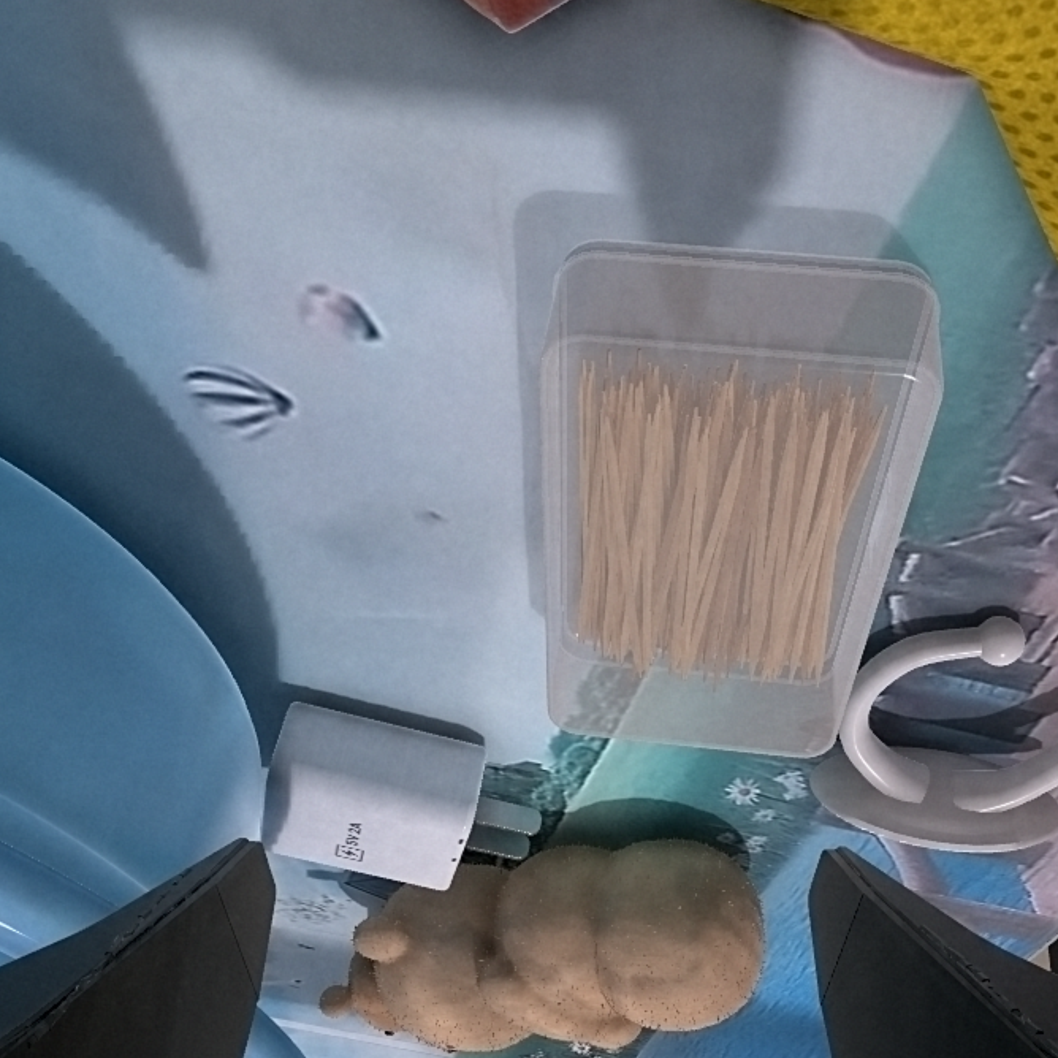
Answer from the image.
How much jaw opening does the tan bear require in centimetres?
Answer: 4.6
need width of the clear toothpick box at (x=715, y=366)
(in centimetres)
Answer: 5.4
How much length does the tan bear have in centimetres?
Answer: 10.5
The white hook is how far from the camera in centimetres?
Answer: 24.8
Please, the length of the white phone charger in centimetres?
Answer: 6.3
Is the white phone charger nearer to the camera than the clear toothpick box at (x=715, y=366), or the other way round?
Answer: clear toothpick box
